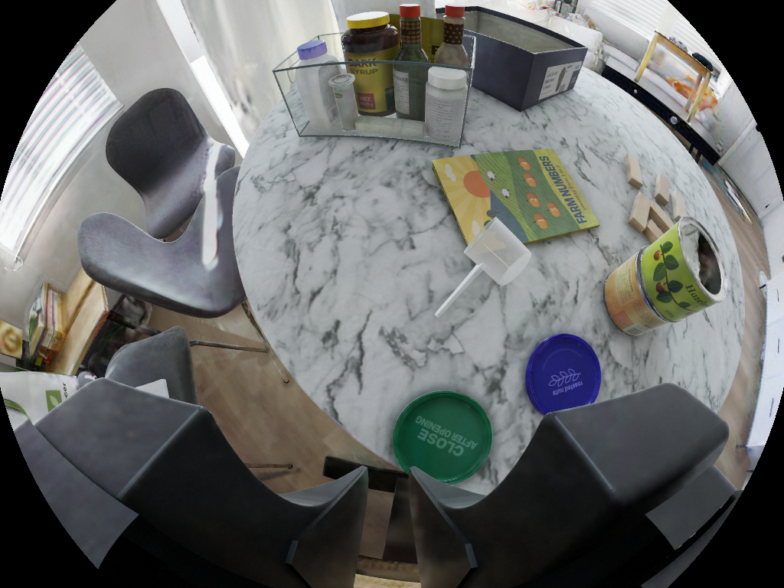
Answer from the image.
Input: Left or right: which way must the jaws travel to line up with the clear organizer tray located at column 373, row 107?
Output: Left.
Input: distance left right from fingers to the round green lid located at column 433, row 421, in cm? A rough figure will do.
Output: Right 4 cm.
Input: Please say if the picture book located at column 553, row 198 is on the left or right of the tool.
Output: Right.
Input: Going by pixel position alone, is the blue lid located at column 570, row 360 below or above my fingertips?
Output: Above.
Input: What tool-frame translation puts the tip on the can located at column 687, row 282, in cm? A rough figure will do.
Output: Right 24 cm; up 8 cm; forward 5 cm.
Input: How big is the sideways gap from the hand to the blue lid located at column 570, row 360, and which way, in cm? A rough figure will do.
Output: Right 18 cm.
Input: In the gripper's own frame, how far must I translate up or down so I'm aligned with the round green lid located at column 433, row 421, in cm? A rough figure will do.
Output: Down 6 cm.
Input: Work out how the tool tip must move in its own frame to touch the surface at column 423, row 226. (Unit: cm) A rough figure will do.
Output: Right 4 cm; up 10 cm; forward 22 cm.
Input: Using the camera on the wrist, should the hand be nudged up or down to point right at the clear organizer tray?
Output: Up.
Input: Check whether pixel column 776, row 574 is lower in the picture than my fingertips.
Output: Yes.
